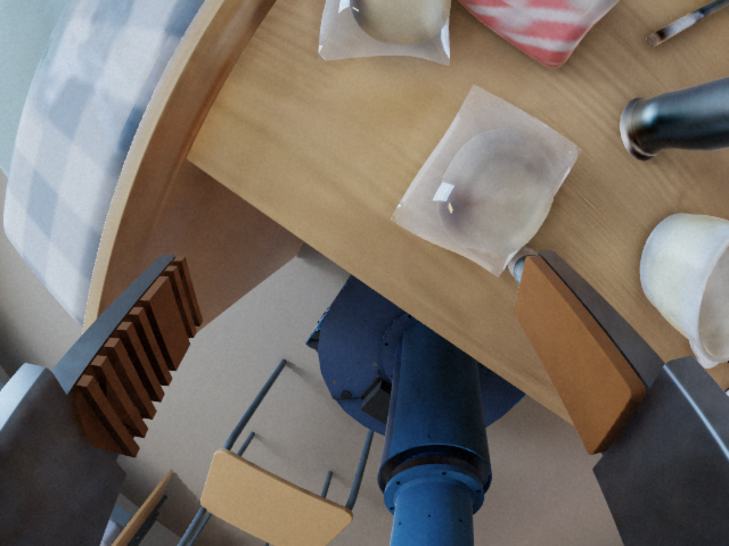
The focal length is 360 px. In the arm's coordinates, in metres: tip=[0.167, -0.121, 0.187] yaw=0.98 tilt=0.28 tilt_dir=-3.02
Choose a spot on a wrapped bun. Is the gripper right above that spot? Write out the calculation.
Wrapped bun: pixel (475, 182)
Where the gripper would land: (404, 201)
Error right in the image ~ 0.040 m
Error up in the image ~ 0.016 m
Image right, in the arm's axes = (cos(yaw), sin(yaw)) = (cos(0.98), sin(0.98)) = (0.557, 0.830)
Image up, in the arm's axes = (-sin(yaw), cos(yaw)) = (-0.830, 0.557)
Move = error right * image right + error up * image up = 0.040 * (0.557, 0.830) + 0.016 * (-0.830, 0.557) = (0.009, 0.042) m
Target = tip + move = (0.167, -0.121) + (0.009, 0.042) = (0.176, -0.079) m
Distance to move = sqrt(0.009**2 + 0.042**2) = 0.043 m
Lined up (within 0.02 m)? 0.043 >= 0.02, so no
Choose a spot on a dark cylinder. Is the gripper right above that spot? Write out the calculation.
Dark cylinder: pixel (679, 120)
Where the gripper would land: (404, 201)
Error right in the image ~ 0.155 m
Error up in the image ~ 0.065 m
Image right, in the arm's axes = (cos(yaw), sin(yaw)) = (cos(0.98), sin(0.98)) = (0.557, 0.830)
Image up, in the arm's axes = (-sin(yaw), cos(yaw)) = (-0.830, 0.557)
Move = error right * image right + error up * image up = 0.155 * (0.557, 0.830) + 0.065 * (-0.830, 0.557) = (0.032, 0.165) m
Target = tip + move = (0.167, -0.121) + (0.032, 0.165) = (0.199, 0.044) m
Distance to move = sqrt(0.032**2 + 0.165**2) = 0.168 m
Lined up (within 0.02 m)? 0.168 >= 0.02, so no
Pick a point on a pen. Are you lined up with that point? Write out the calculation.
Pen: pixel (669, 29)
Where the gripper would land: (404, 201)
Error right in the image ~ 0.197 m
Error up in the image ~ 0.146 m
Image right, in the arm's axes = (cos(yaw), sin(yaw)) = (cos(0.98), sin(0.98)) = (0.557, 0.830)
Image up, in the arm's axes = (-sin(yaw), cos(yaw)) = (-0.830, 0.557)
Move = error right * image right + error up * image up = 0.197 * (0.557, 0.830) + 0.146 * (-0.830, 0.557) = (-0.011, 0.245) m
Target = tip + move = (0.167, -0.121) + (-0.011, 0.245) = (0.156, 0.124) m
Distance to move = sqrt((-0.011)**2 + 0.245**2) = 0.245 m
Lined up (within 0.02 m)? 0.245 >= 0.02, so no
